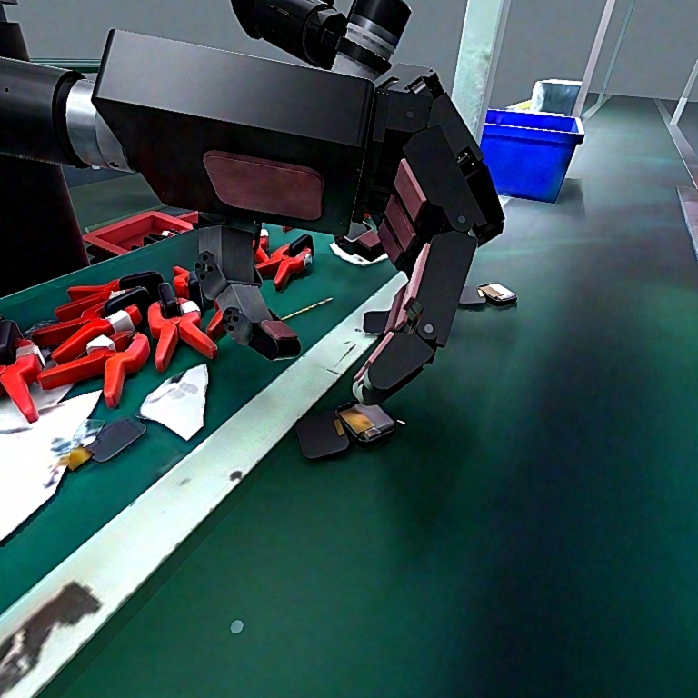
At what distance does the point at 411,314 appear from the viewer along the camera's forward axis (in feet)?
0.744

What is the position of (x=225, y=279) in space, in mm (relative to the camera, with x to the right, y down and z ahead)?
(-87, -49, 312)

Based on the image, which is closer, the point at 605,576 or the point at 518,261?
the point at 605,576

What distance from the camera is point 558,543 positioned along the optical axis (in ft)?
0.834

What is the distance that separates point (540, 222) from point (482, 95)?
0.352 m

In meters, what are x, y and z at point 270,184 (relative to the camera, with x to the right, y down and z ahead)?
(-0.045, -0.093, 0.250)

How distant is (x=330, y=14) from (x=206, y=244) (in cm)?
46.3

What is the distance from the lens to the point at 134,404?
0.331 metres

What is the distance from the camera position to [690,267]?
62.0cm

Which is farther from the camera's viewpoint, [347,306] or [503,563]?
[347,306]

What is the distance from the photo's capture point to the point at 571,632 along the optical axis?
0.215 metres

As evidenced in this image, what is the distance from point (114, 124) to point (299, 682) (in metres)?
0.277

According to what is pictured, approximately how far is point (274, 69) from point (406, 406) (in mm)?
238

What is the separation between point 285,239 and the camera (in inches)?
24.66

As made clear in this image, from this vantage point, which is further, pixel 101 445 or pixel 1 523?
pixel 101 445

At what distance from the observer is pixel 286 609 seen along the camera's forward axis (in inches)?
8.51

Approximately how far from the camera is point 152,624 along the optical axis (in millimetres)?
207
